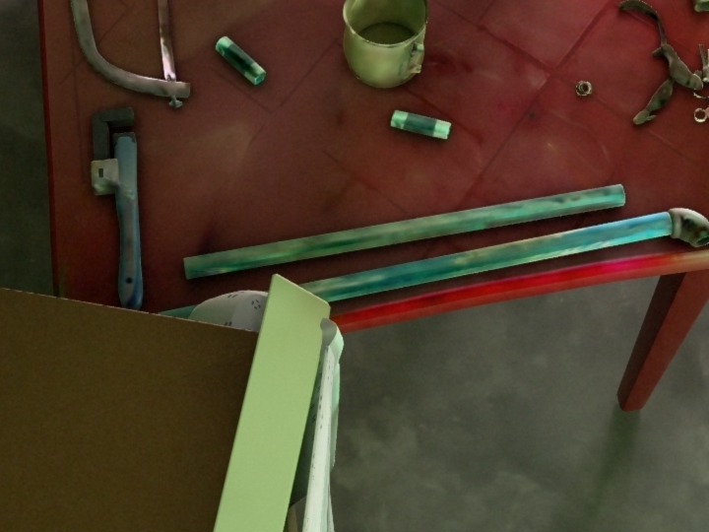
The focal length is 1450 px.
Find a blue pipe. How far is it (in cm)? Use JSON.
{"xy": [623, 232], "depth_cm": 166.7}
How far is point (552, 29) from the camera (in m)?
1.795
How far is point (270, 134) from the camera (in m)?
1.780
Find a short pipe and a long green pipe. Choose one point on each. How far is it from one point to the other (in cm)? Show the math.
Short pipe: at (421, 123), depth ≈ 174.5 cm
Long green pipe: at (265, 255), depth ≈ 170.1 cm
Difference across the image ≈ 24.9 cm
Depth difference = 174.5 - 170.1 = 4.4 cm
Total distance = sqrt(difference across the image^2 + depth difference^2) = sqrt(24.9^2 + 4.4^2) = 25.3 cm
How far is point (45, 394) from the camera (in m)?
1.380
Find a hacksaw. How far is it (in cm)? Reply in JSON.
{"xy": [170, 78], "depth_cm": 180.9}
